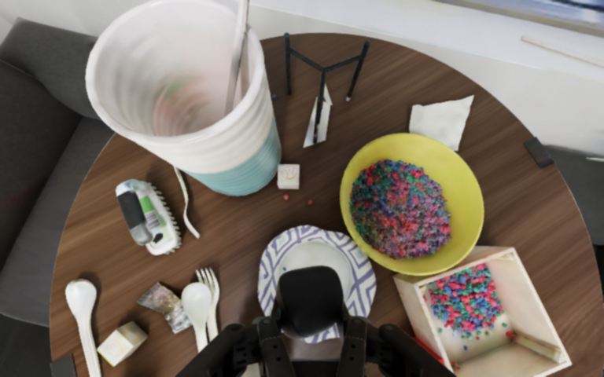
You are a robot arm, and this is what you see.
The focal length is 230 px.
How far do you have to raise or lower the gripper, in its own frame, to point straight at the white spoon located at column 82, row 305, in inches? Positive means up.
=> -2.3
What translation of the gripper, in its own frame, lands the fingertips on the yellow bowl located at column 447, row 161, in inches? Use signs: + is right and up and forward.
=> (7.3, 5.3, 4.4)
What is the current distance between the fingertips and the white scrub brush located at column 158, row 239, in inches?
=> 8.8
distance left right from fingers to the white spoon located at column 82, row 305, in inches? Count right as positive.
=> -11.7
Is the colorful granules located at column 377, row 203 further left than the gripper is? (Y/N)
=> N.
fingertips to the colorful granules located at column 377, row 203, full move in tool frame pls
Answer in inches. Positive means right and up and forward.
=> (4.0, 3.0, 5.0)
